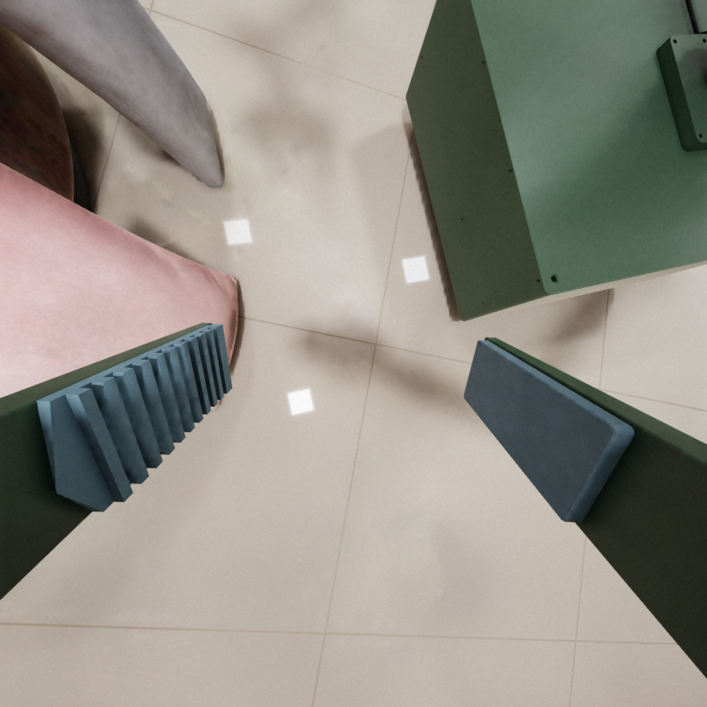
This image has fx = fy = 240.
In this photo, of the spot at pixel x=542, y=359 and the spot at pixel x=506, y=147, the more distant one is the spot at pixel x=542, y=359.
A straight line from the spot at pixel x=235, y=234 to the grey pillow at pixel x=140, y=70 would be 22.5 cm long.
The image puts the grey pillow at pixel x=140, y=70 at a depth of 32.2 cm.
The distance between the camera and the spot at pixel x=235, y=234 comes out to 49.5 cm.
